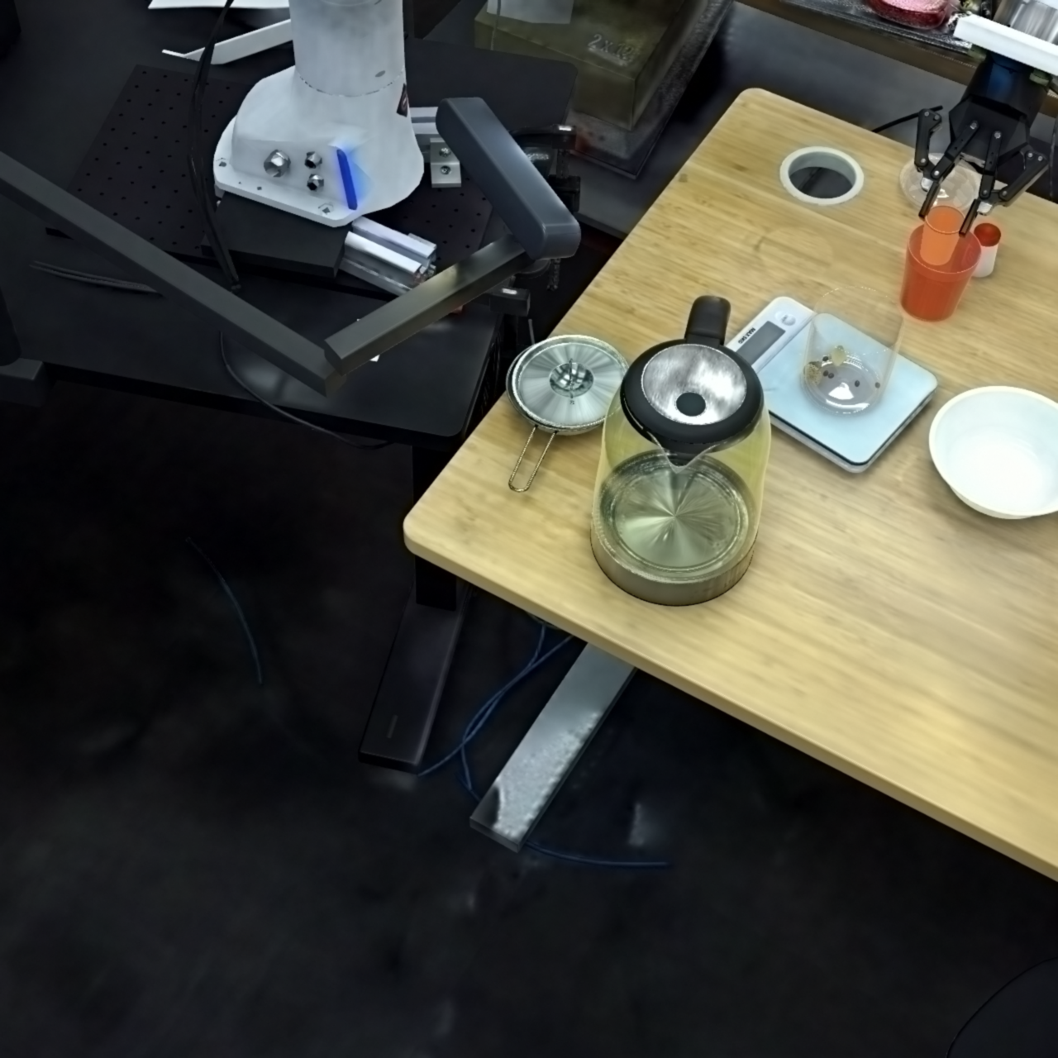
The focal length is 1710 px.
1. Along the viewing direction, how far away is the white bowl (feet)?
5.5 ft
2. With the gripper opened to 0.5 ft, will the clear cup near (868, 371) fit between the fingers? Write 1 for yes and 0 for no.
1
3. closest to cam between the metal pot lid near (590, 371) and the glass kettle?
the glass kettle
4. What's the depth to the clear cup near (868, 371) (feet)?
5.4 ft
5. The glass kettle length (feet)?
0.9 ft
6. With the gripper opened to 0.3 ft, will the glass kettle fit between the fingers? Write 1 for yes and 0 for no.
0
